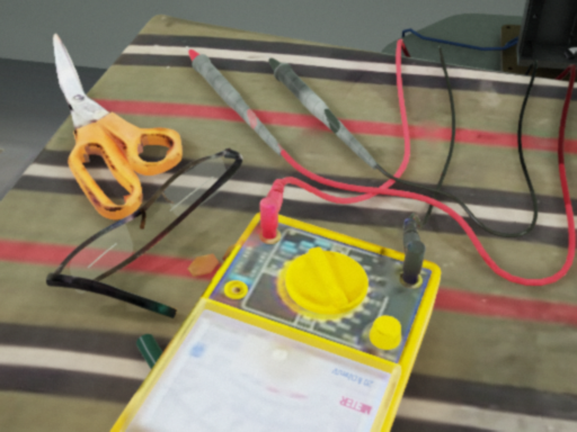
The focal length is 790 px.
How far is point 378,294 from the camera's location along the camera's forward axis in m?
0.38

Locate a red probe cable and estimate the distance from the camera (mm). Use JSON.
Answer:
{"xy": [567, 266], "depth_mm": 429}

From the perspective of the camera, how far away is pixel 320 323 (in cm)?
36.0

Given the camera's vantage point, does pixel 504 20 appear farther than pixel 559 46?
Yes

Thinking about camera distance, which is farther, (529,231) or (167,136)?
(167,136)

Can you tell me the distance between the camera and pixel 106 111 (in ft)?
1.75

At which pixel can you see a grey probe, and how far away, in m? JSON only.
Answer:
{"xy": [283, 73], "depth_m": 0.554}

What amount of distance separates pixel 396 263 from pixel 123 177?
185 millimetres

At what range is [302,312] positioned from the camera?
14.35 inches

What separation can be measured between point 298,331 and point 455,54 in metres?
0.94

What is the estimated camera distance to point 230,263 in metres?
0.39

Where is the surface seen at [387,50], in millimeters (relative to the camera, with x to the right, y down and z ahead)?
(153, -258, 1223)

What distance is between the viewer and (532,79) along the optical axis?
21.74 inches

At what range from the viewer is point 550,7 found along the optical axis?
3.549 feet

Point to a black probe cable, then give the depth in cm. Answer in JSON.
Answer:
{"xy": [449, 195], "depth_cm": 47.0}

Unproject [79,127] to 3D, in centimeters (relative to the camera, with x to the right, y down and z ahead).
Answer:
(-13.9, -5.9, 52.5)

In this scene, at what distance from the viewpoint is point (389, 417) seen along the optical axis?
32.7 cm

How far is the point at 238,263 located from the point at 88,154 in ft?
0.57

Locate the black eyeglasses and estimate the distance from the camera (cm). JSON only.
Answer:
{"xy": [107, 245], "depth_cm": 43.2}

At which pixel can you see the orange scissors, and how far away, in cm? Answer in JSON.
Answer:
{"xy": [124, 141], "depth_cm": 50.7}

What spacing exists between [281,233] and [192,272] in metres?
0.06

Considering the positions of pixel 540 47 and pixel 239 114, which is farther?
pixel 540 47
